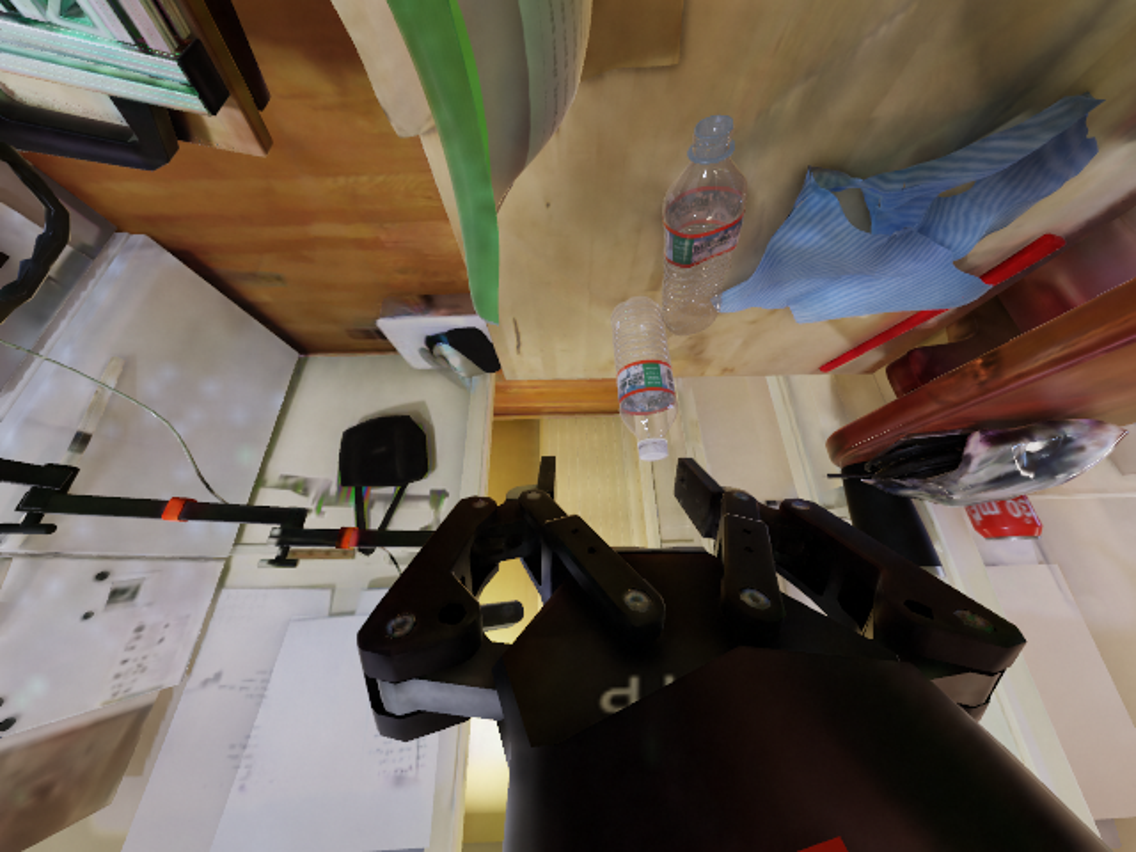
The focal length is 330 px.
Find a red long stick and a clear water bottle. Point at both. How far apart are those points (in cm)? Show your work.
Red long stick: at (1025, 258), depth ≈ 35.3 cm
Clear water bottle: at (631, 323), depth ≈ 39.0 cm
Gap across the image ≈ 41.3 cm
Depth gap = 39.0 - 35.3 = 3.7 cm
Straight-line distance = √(gap across the image² + depth gap²) = √(41.3² + 3.7²) = 41.5 cm
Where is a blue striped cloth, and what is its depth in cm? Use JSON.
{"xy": [815, 284], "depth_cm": 37.0}
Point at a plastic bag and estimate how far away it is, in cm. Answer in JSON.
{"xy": [920, 471], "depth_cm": 44.2}
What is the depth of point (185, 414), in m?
1.361
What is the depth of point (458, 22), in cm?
8.0
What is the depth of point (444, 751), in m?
1.273
